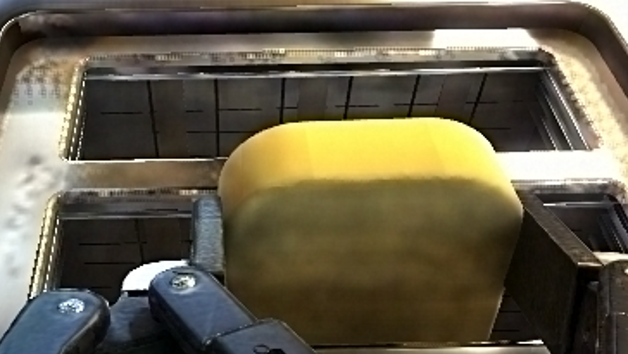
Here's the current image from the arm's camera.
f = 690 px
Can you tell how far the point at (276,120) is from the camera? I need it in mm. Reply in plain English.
The depth of the point at (276,120) is 249 mm.
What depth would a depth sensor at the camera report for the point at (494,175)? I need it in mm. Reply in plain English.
Measured from the camera, the point at (494,175) is 149 mm away.
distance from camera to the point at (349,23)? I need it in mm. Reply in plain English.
In this image, the depth of the point at (349,23) is roughly 227 mm.
